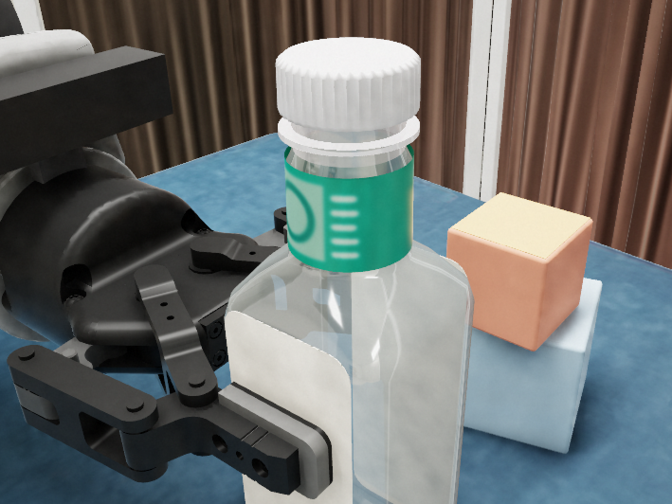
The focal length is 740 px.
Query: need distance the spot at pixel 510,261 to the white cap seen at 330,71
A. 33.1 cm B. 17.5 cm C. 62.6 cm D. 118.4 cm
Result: B
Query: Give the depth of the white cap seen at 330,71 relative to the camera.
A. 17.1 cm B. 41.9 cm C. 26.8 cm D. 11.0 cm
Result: A
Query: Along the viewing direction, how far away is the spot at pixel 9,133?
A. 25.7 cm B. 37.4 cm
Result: A
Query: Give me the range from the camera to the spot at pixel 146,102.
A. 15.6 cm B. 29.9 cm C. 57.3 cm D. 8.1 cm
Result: B
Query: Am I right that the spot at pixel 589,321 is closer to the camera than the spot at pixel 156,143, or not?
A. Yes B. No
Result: A
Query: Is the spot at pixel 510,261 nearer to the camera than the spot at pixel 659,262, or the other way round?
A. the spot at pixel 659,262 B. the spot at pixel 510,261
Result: B
